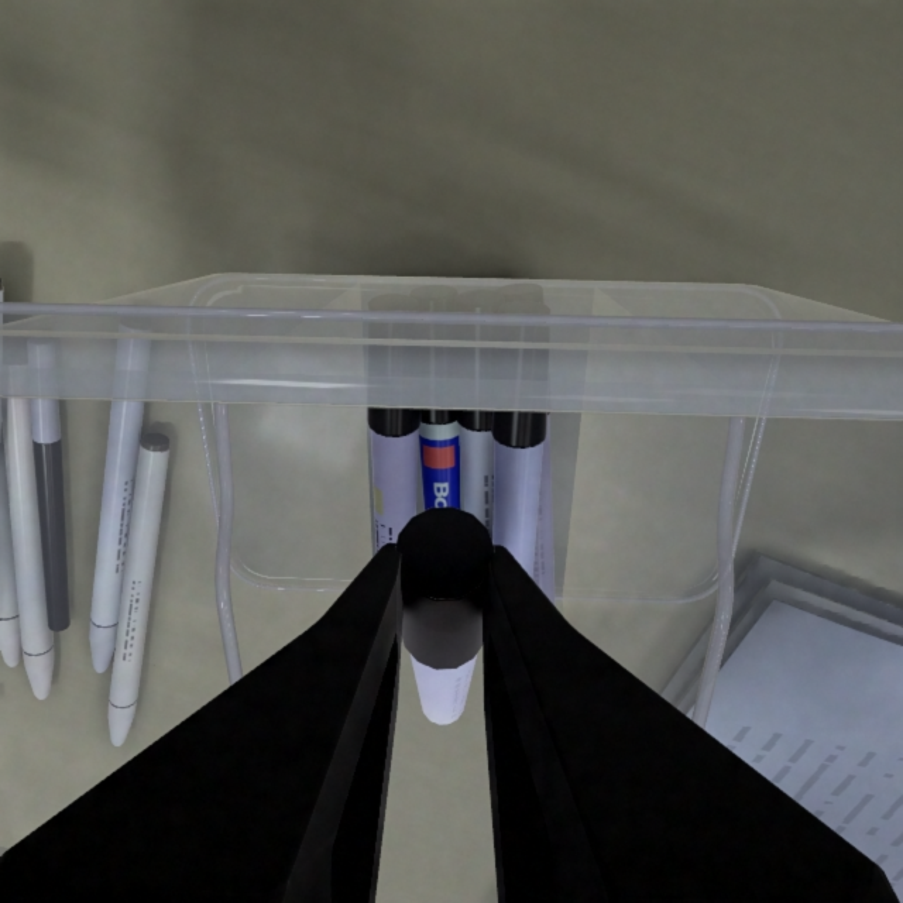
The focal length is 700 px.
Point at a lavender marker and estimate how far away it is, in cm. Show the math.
Pixel: (515, 521)
Edges: (493, 509), (537, 510)
Apparent size = sqrt((537 - 493)^2 + (510 - 509)^2) = 44 px
Physical size ≈ 1.5 cm
Depth = focal length * physical size / apparent size = 700 * 1.5 / 44 = 23.9 cm
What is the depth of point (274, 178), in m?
0.231
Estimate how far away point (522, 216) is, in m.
0.234
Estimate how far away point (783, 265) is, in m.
0.238
